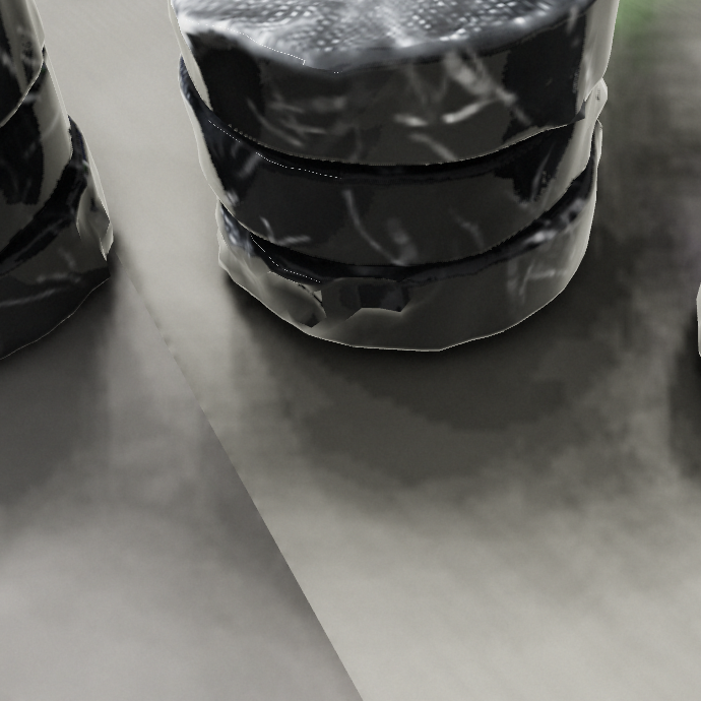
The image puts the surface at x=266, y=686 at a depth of 152 mm.
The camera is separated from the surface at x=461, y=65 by 148 mm.
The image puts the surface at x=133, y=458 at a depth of 182 mm.
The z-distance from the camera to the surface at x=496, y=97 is 154 mm.
